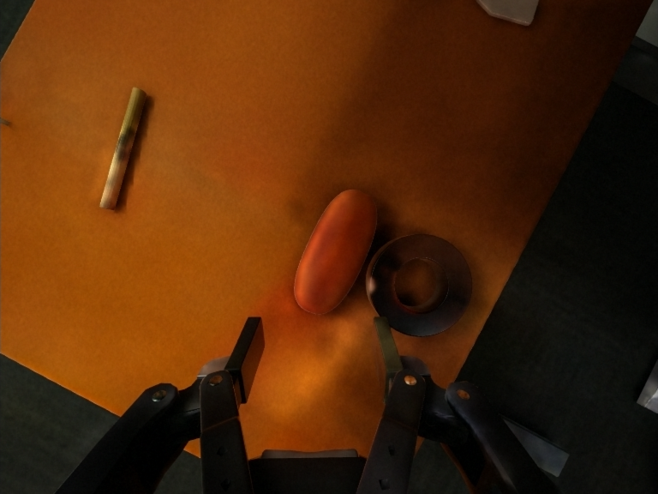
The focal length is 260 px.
the camera and the surface at (613, 190) more than 2000 millimetres apart? (yes/no) No.
What's the z-distance of the reddish-orange oval capsule at pixel (324, 258) from the camera? (Unit: mm) Don't use digits. One hundred sixty-four millimetres.
So how far away from us is the thin cylindrical stick at pixel (107, 196) in this picture? (Unit: mm) Don't use digits. One hundred seventy-eight millimetres.
What is the true 3D distance from the thin cylindrical stick at pixel (107, 196) to the surface at (186, 111)? (Unit: mm) Don't use digits. Seventy-nine millimetres.
100 millimetres — is the surface at (186, 111) closer than that to the camera? (yes/no) No.
Give me the depth of the surface at (415, 263). (Unit: mm) Don't use digits. One hundred eighty-seven millimetres.
